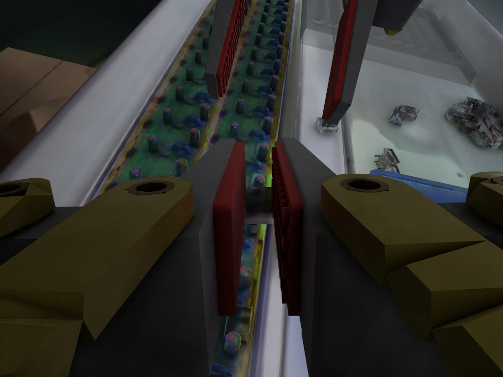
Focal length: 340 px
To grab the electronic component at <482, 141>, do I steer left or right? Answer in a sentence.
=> Horizontally, the electronic component at <482, 141> is offset from the gripper to the right.
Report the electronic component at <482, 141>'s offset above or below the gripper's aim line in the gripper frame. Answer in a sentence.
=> The up/down offset of the electronic component at <482, 141> from the tool axis, in the gripper's own frame, is 0.019 m down.
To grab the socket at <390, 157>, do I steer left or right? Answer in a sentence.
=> Horizontally, the socket at <390, 157> is offset from the gripper to the right.
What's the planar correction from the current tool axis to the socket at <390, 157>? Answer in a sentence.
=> Aligning the claw with the socket at <390, 157> in the end effector's frame takes 0.089 m right and 0.022 m down.
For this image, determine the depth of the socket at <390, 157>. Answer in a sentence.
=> The camera sees the socket at <390, 157> at a depth of 0.227 m.
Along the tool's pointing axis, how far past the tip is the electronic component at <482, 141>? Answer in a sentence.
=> The axial distance from the jaws to the electronic component at <482, 141> is 0.170 m.
